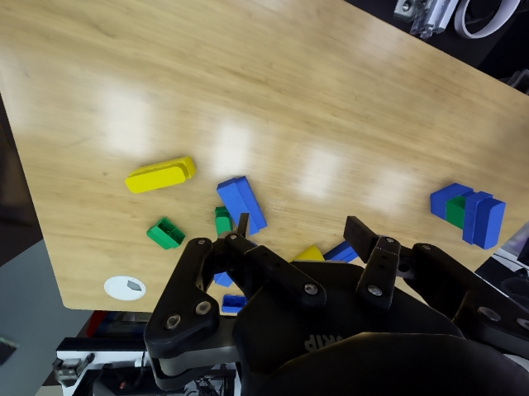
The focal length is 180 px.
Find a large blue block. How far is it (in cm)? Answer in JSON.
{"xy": [235, 200], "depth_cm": 34.5}
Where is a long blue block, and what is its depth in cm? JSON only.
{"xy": [482, 210], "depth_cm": 33.6}
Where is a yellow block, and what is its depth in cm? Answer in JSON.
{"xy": [165, 176], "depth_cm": 28.1}
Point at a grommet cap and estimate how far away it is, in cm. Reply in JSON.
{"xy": [116, 286], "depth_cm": 44.4}
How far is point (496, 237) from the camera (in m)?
0.36
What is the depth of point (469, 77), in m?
0.33
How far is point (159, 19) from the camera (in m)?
0.24
